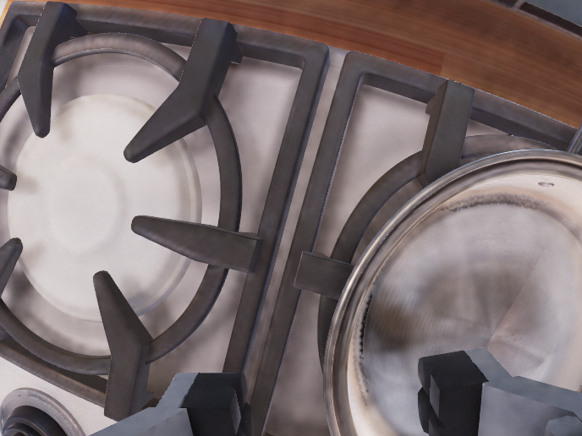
> distance camera point (524, 134)
No need to be exact. Reply in plain English.
Point (524, 134) is at a depth of 0.13 m.
> distance camera point (578, 170)
No need to be exact. Reply in plain English.
Point (578, 170) is at a depth of 0.08 m.
> distance camera point (133, 261)
No need to be exact. Reply in plain English.
Point (133, 261) is at a depth of 0.13 m.
> distance camera point (335, 388)
No need to be exact. Reply in plain English.
Point (335, 388) is at a depth of 0.09 m.
> distance camera point (325, 42)
No need to be exact. Reply in plain English.
Point (325, 42) is at a depth of 0.15 m.
> distance camera point (420, 219)
No need to be exact. Reply in plain English.
Point (420, 219) is at a depth of 0.09 m.
> How far does the camera sit from point (27, 24)? No need to be exact. Reply in plain English.
Point (27, 24) lies at roughly 0.14 m from the camera.
